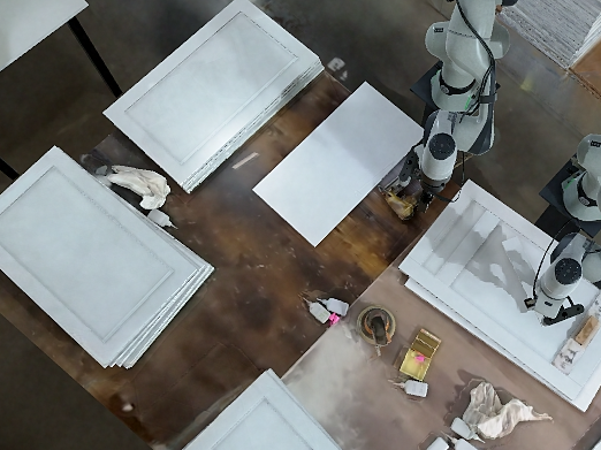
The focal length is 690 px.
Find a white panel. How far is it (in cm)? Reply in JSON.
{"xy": [92, 242], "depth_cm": 217.1}
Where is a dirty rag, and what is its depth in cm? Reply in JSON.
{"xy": [492, 420], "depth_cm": 201.7}
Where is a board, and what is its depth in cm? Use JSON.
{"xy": [587, 327], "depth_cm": 212.2}
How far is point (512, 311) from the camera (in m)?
2.16
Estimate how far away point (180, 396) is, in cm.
209.4
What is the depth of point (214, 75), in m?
2.40
